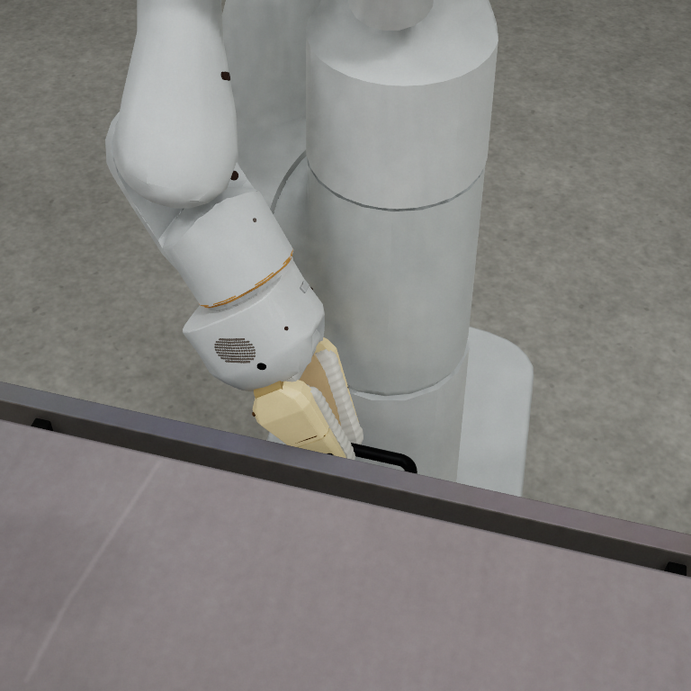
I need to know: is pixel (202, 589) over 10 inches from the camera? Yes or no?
Yes
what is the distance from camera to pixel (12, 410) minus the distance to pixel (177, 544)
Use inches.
~9.0 inches
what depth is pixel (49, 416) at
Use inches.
~29.0 inches
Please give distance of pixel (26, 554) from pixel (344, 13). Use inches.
~15.8 inches
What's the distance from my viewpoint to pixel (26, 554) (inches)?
~20.1 inches
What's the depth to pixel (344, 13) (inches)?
~25.5 inches
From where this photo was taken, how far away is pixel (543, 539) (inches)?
~27.1 inches
